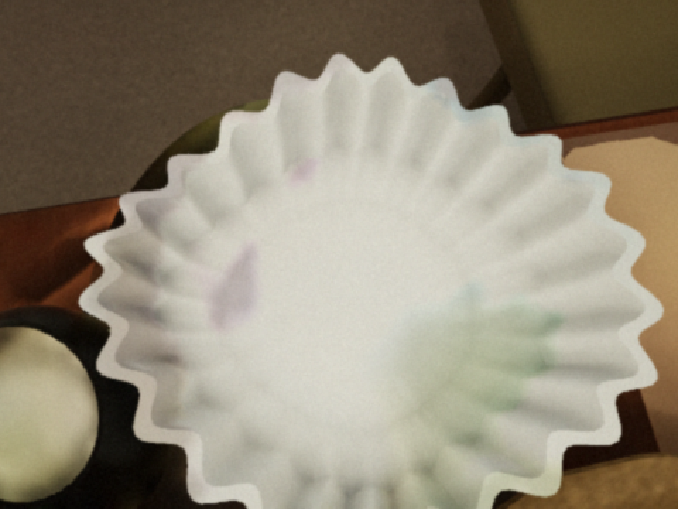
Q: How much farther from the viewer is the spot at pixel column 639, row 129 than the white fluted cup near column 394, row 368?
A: 6.5 cm.
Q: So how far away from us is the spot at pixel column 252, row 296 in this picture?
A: 18.3 cm.
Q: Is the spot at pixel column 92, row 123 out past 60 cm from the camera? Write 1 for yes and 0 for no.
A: 1
